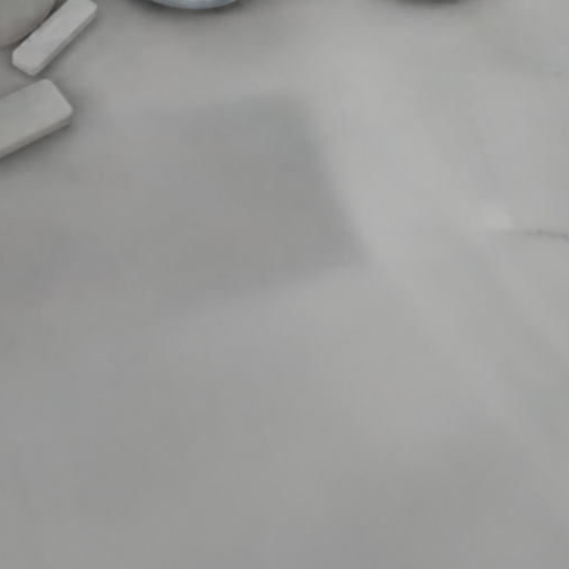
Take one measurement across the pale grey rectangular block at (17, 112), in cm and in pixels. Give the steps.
Physical span ≈ 3.5 cm
Edge pixels: (9, 95), (32, 142)
Span in the image = sqrt((32 - 9)^2 + (142 - 95)^2) = 52 px
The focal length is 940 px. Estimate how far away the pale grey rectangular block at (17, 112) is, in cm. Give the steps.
Depth = focal length * physical span / span in the image = 940 * 3.5 / 52 = 63.3 cm
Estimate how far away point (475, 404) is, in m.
0.57
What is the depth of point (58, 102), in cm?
61.3
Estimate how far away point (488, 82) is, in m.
0.72
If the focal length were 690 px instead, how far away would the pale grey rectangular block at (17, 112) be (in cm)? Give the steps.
Depth = focal length * physical span / span in the image = 690 * 3.5 / 52 = 46.4 cm
